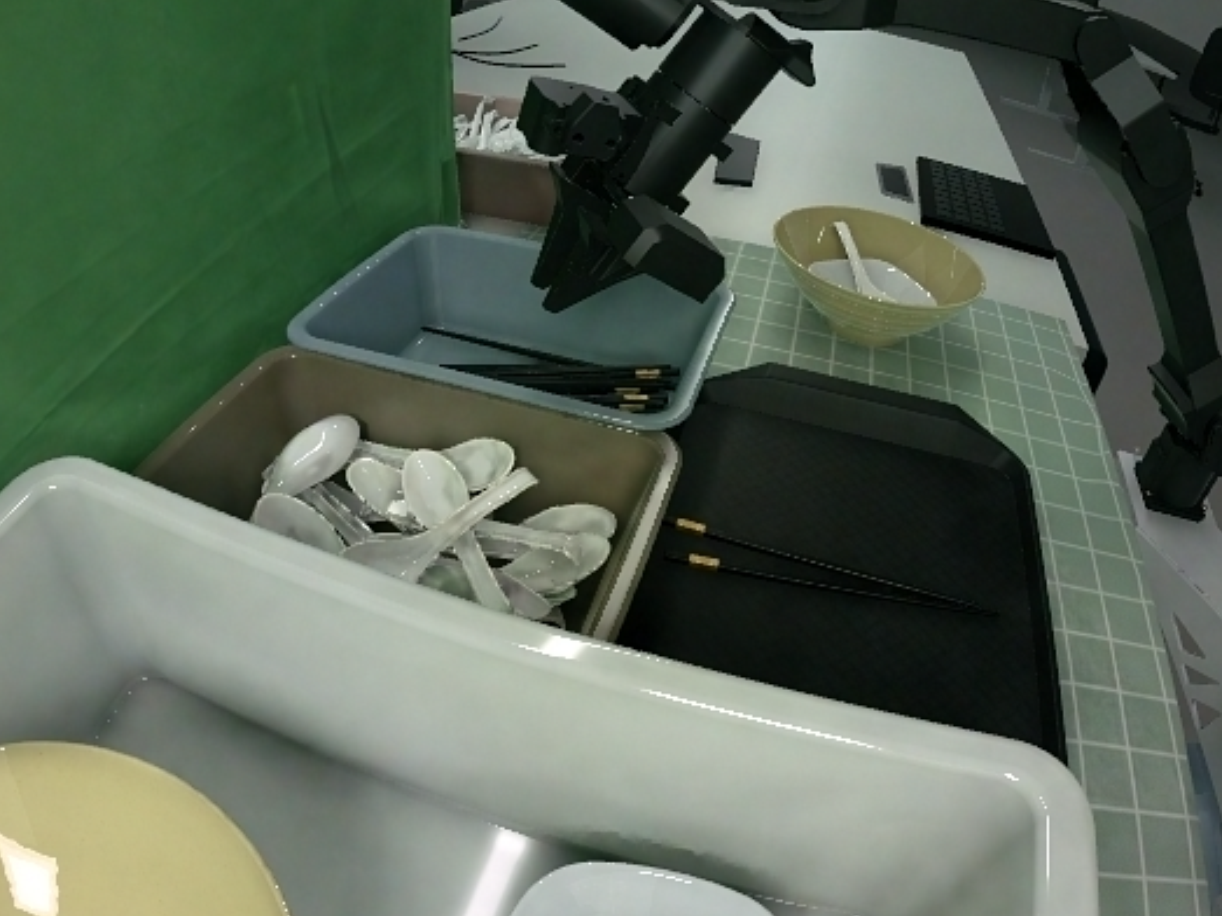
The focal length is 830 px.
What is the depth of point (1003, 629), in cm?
52.8
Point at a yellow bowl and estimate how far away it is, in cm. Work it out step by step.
Position in the image: (861, 316)
Endpoints: (780, 255), (972, 303)
Apparent size = sqrt((972 - 780)^2 + (303 - 255)^2) = 198 px
Physical size: about 18.6 cm
Distance = focal length * physical size / apparent size = 830 * 18.6 / 198 = 78.0 cm
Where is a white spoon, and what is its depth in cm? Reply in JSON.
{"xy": [417, 557], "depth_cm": 47.0}
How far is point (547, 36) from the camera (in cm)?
181.7
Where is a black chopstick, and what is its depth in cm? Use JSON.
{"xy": [690, 557], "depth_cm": 54.4}
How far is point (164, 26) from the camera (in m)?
0.368
